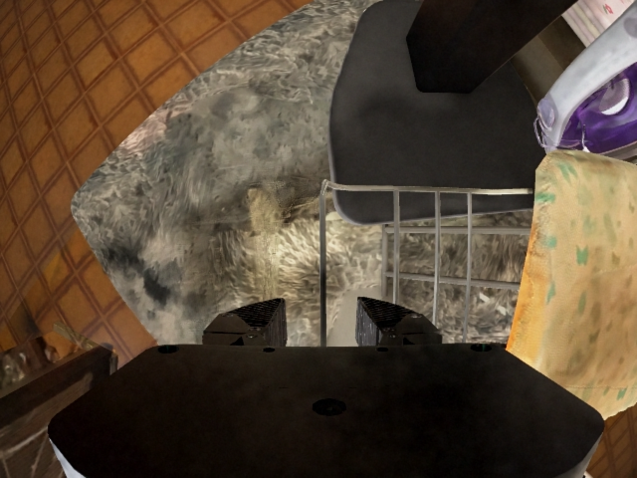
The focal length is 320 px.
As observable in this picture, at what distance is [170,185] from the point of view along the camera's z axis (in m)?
0.943

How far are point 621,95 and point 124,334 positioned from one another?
134.8 centimetres

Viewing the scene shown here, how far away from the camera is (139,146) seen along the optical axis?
0.938m

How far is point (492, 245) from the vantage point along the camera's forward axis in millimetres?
950

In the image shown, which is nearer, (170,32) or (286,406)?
(286,406)

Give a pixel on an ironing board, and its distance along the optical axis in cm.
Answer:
(577,328), 19.5 cm

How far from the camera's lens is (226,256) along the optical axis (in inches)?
37.42

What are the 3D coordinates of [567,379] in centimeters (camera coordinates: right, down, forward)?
(21.1, 11.9, 19.7)

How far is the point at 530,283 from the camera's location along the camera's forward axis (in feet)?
0.648

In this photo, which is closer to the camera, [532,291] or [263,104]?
[532,291]

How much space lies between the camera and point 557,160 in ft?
0.639

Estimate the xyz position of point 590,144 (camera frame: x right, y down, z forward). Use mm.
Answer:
(281, -97, 239)

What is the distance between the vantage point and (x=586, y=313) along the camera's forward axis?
19.5 cm

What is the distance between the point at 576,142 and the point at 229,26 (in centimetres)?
112.8

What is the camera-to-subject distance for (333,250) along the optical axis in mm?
950

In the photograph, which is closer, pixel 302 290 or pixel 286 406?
pixel 286 406

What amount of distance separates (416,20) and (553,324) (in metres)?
0.656

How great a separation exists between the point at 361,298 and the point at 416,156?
564 millimetres
